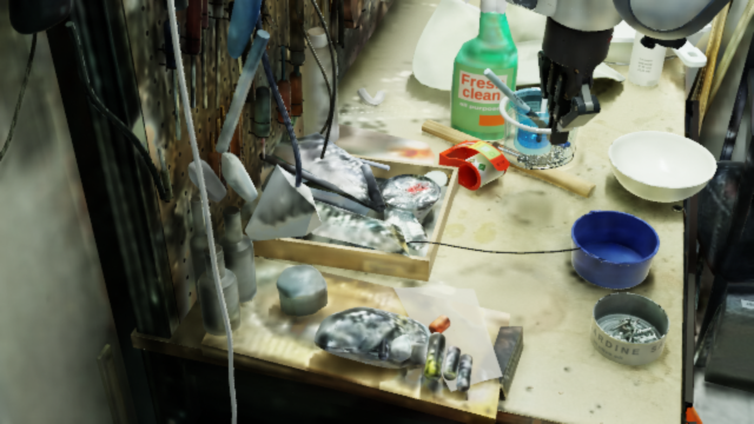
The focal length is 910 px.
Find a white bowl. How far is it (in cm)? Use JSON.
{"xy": [646, 174], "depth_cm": 128.1}
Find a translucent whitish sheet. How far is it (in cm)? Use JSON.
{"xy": [436, 313], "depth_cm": 102.5}
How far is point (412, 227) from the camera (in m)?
1.14
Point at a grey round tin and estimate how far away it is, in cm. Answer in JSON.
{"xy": [642, 318], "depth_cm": 104.5}
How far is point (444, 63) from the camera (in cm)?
147.1
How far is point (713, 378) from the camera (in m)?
2.21
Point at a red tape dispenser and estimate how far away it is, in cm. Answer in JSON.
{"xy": [478, 172], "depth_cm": 123.4}
